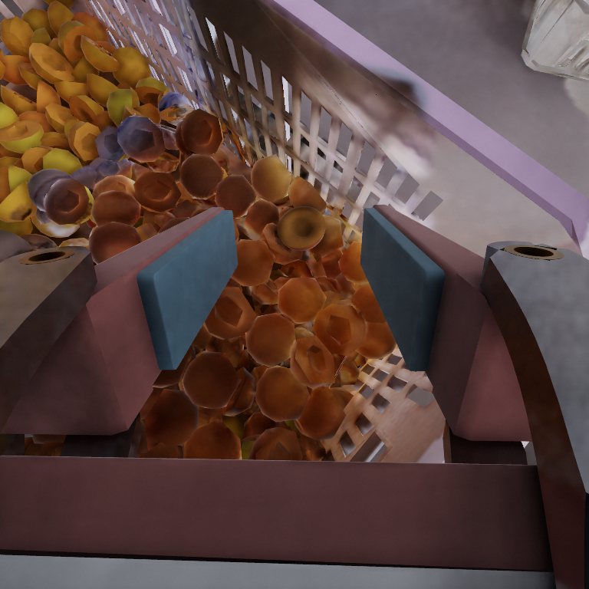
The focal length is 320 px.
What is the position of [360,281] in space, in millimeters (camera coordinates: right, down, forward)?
(52, -10, 247)

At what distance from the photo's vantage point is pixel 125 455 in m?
0.045

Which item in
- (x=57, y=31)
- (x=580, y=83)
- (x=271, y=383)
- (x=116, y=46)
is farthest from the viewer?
(x=580, y=83)

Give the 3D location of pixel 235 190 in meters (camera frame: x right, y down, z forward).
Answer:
(-0.046, -0.081, 0.246)

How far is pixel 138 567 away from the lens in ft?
0.046

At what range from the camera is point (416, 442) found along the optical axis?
0.458ft

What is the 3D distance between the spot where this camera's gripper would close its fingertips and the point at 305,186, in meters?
0.139

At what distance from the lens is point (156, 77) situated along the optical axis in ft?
1.106

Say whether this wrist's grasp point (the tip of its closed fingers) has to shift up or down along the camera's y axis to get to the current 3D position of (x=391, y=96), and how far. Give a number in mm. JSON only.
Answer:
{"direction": "up", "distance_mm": 69}

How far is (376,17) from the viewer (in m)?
0.440

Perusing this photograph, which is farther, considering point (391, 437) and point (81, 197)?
point (81, 197)

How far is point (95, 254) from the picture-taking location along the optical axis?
209 millimetres

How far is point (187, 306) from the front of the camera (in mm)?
65

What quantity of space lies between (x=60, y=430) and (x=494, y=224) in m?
0.183

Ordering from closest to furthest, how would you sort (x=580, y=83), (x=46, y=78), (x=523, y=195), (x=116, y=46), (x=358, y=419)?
(x=523, y=195)
(x=358, y=419)
(x=46, y=78)
(x=116, y=46)
(x=580, y=83)

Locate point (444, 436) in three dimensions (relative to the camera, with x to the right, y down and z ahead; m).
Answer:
(0.024, 0.023, 0.050)

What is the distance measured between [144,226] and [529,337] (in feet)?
0.922

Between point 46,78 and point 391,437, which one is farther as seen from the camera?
point 46,78

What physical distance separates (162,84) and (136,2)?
0.068 metres

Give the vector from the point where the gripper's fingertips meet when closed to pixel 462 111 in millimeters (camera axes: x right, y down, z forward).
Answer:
(72, -60, 29)

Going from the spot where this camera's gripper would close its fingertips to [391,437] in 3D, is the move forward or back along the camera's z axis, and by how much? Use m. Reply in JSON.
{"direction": "forward", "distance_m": 0.053}

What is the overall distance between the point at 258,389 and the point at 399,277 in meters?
0.154

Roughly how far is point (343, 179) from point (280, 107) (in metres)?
0.064

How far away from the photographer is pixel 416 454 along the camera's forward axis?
0.438 ft

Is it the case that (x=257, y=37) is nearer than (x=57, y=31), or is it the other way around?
(x=257, y=37)

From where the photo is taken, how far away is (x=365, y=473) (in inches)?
0.70
